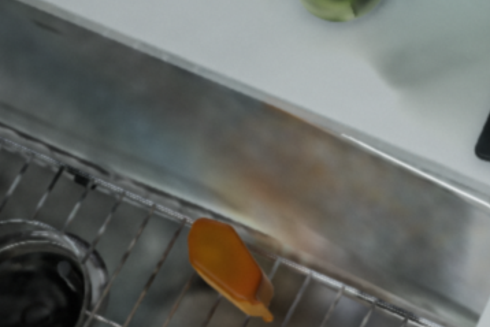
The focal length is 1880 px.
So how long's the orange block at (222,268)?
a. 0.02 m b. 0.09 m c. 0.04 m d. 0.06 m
b
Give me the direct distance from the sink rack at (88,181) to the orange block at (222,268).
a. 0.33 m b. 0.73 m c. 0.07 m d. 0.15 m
d
